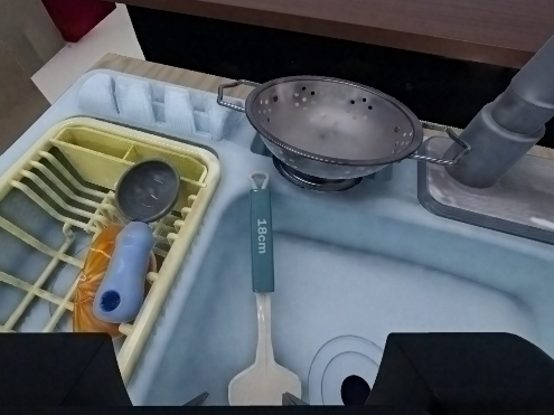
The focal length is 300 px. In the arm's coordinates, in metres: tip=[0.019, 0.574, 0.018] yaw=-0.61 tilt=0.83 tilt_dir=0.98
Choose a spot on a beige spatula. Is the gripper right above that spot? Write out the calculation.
Beige spatula: pixel (274, 380)
Going straight down, the gripper lands at: (247, 397)
Gap right in the image ≈ 0.014 m
Gap up in the image ≈ 0.008 m
Image right, in the arm's axes = (cos(yaw), sin(yaw)) = (cos(-0.61), sin(-0.61)) = (0.820, -0.573)
Image up, in the arm's axes = (-sin(yaw), cos(yaw)) = (0.573, 0.820)
Move = gap right × image right + gap up × image up = 0.014 × (0.820, -0.573) + 0.008 × (0.573, 0.820) = (0.016, -0.001) m
Target = tip + move = (0.019, 0.574) + (0.016, -0.001) = (0.035, 0.573) m
Length of the move = √(0.016² + (-0.001)²) = 0.016 m
Lined up (within 0.02 m)? 0.016 < 0.02, so yes
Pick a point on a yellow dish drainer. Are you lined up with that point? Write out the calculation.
Yellow dish drainer: pixel (84, 138)
Going straight down, the gripper lands at: (247, 397)
Gap right in the image ≈ -0.117 m
Gap up in the image ≈ 0.150 m
Image right, in the arm's axes = (cos(yaw), sin(yaw)) = (cos(-0.61), sin(-0.61)) = (0.820, -0.573)
Image up, in the arm's axes = (-sin(yaw), cos(yaw)) = (0.573, 0.820)
Move = gap right × image right + gap up × image up = -0.117 × (0.820, -0.573) + 0.150 × (0.573, 0.820) = (-0.010, 0.190) m
Target = tip + move = (0.019, 0.574) + (-0.010, 0.190) = (0.009, 0.764) m
Length of the move = √((-0.010)² + 0.190²) = 0.190 m
Lined up (within 0.02 m)? 0.190 ≥ 0.02, so no
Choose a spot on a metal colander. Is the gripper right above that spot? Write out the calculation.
Metal colander: pixel (336, 139)
Going straight down, the gripper lands at: (247, 397)
Gap right in the image ≈ 0.062 m
Gap up in the image ≈ 0.142 m
Image right, in the arm's axes = (cos(yaw), sin(yaw)) = (cos(-0.61), sin(-0.61)) = (0.820, -0.573)
Image up, in the arm's axes = (-sin(yaw), cos(yaw)) = (0.573, 0.820)
Move = gap right × image right + gap up × image up = 0.062 × (0.820, -0.573) + 0.142 × (0.573, 0.820) = (0.132, 0.081) m
Target = tip + move = (0.019, 0.574) + (0.132, 0.081) = (0.151, 0.655) m
Length of the move = √(0.132² + 0.081²) = 0.155 m
Lined up (within 0.02 m)? 0.155 ≥ 0.02, so no
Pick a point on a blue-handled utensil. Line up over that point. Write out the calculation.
Blue-handled utensil: pixel (162, 189)
Going straight down, the gripper lands at: (247, 397)
Gap right in the image ≈ -0.051 m
Gap up in the image ≈ 0.103 m
Image right, in the arm's axes = (cos(yaw), sin(yaw)) = (cos(-0.61), sin(-0.61)) = (0.820, -0.573)
Image up, in the arm's axes = (-sin(yaw), cos(yaw)) = (0.573, 0.820)
Move = gap right × image right + gap up × image up = -0.051 × (0.820, -0.573) + 0.103 × (0.573, 0.820) = (0.017, 0.114) m
Target = tip + move = (0.019, 0.574) + (0.017, 0.114) = (0.036, 0.688) m
Length of the move = √(0.017² + 0.114²) = 0.115 m
Lined up before the move (within 0.02 m)? 0.115 ≥ 0.02, so no
